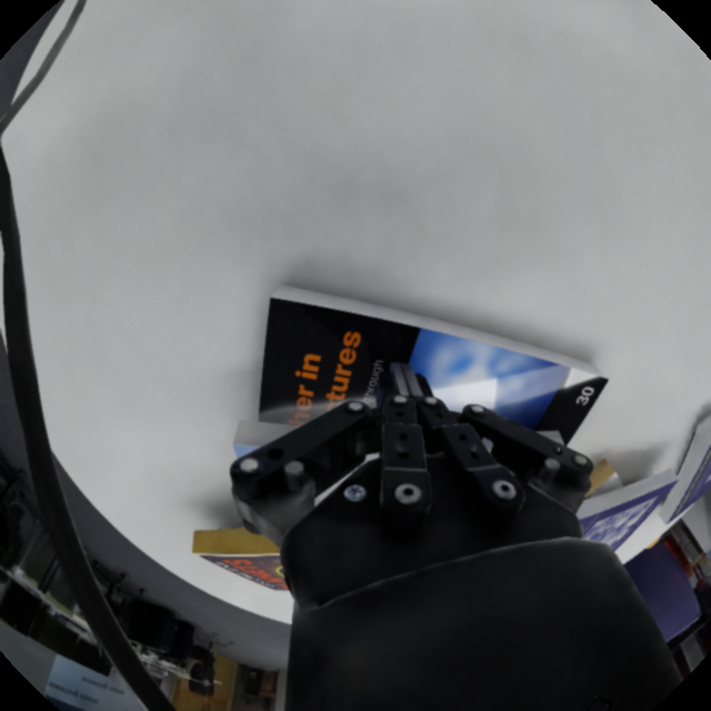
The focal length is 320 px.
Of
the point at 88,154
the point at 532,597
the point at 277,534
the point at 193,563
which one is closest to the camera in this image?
the point at 532,597

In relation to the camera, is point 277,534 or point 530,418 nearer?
point 277,534

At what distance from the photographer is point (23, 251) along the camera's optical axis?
14.5cm

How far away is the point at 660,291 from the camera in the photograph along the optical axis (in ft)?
0.551

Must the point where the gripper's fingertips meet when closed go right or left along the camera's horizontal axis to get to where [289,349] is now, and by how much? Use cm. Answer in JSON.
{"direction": "left", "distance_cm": 5.7}

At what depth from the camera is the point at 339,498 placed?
78mm

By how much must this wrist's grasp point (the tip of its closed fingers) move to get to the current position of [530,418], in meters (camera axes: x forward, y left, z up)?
(0.021, -0.096, -0.030)

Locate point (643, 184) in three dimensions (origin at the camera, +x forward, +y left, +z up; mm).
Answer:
(135, -203, 120)

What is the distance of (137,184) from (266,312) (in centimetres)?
11.6

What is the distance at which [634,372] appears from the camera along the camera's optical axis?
199mm

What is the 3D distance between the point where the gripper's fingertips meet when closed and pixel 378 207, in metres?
0.092

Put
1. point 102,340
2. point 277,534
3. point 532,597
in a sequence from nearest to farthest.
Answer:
1. point 532,597
2. point 277,534
3. point 102,340

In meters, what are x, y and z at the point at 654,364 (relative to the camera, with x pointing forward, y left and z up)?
(0.197, -0.269, -0.008)

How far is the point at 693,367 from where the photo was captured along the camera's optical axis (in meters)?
0.200

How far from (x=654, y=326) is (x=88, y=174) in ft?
1.425

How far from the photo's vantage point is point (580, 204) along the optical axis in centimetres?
14.7

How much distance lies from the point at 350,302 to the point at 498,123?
13.3 cm

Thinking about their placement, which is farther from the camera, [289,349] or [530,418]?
[530,418]

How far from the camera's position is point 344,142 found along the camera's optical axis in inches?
5.40

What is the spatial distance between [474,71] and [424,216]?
0.095 metres

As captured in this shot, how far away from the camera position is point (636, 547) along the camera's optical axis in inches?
15.04

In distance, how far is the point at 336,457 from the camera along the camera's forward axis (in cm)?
10.6

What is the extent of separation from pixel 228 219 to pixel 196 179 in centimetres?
3.2

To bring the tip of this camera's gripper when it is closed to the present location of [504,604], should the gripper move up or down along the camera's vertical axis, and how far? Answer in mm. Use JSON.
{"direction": "down", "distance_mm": 19}

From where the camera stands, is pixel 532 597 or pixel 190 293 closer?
pixel 532 597

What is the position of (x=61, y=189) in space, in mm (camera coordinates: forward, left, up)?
(131, 203, 115)

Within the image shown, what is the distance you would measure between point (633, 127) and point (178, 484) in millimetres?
463
